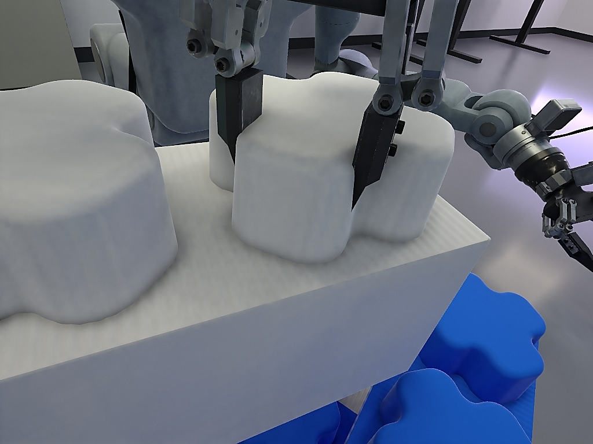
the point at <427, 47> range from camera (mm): 100
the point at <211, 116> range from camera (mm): 185
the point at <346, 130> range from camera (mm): 160
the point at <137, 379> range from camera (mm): 140
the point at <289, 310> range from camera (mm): 155
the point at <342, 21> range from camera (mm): 621
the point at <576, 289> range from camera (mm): 916
